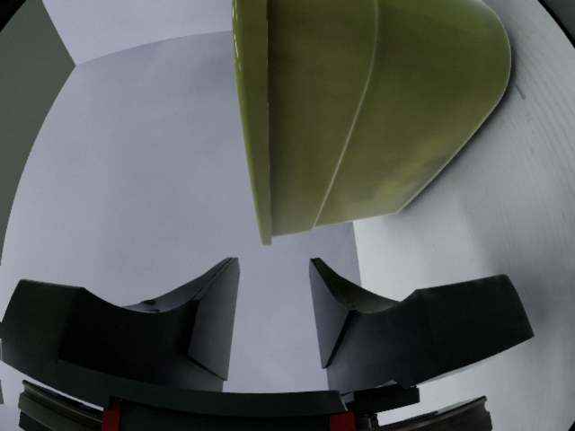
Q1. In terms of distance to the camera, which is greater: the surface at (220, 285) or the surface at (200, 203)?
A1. Between the surface at (200, 203) and the surface at (220, 285), the one that lies farther from the camera is the surface at (200, 203).

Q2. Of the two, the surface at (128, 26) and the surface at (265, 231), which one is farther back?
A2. Depth comparison of the surface at (128, 26) and the surface at (265, 231): the farther is the surface at (128, 26).

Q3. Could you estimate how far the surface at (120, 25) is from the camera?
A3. The scene depth at the surface at (120, 25) is 597 mm.

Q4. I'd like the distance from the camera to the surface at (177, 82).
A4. As far as I can tell, the surface at (177, 82) is 612 mm from the camera.

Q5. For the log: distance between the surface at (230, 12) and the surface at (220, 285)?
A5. distance from the surface at (230, 12) to the surface at (220, 285) is roughly 895 mm

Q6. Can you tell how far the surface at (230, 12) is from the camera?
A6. The depth of the surface at (230, 12) is 652 mm.

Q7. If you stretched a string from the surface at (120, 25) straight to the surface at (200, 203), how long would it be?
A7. The direct distance between the surface at (120, 25) and the surface at (200, 203) works out to 763 mm.

